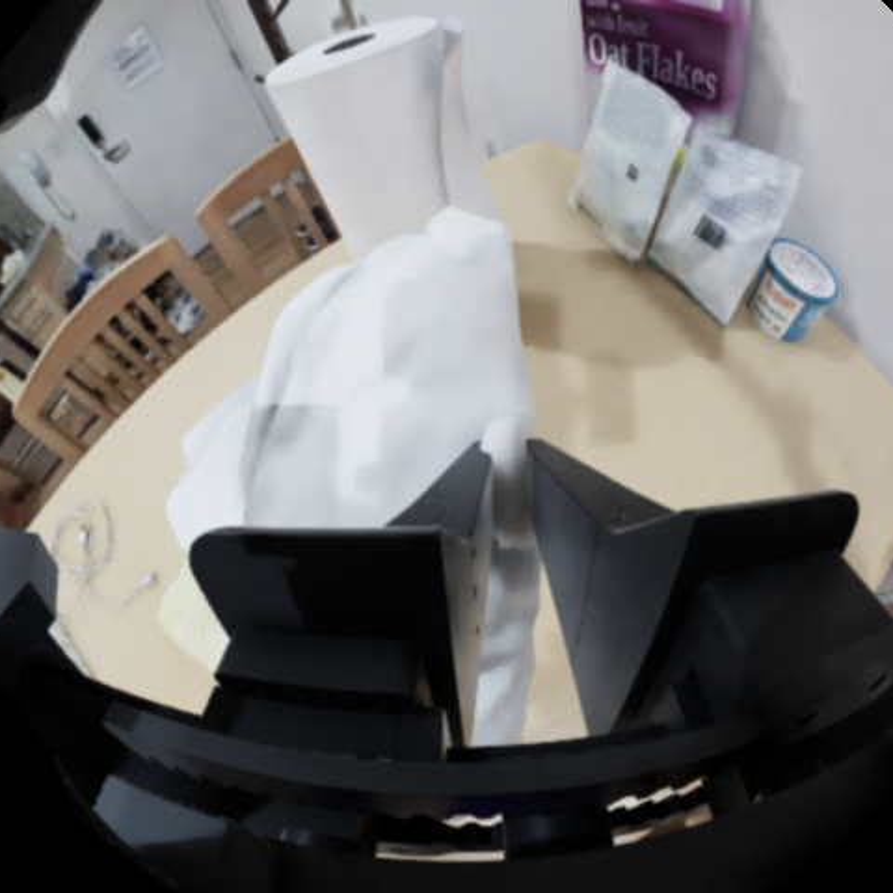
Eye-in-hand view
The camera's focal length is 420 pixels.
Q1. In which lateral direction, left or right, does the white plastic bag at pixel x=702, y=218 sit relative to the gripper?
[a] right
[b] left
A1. a

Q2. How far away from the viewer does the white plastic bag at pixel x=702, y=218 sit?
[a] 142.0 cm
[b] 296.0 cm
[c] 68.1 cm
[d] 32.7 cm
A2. d

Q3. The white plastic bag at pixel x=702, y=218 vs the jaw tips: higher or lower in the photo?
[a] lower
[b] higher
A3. b

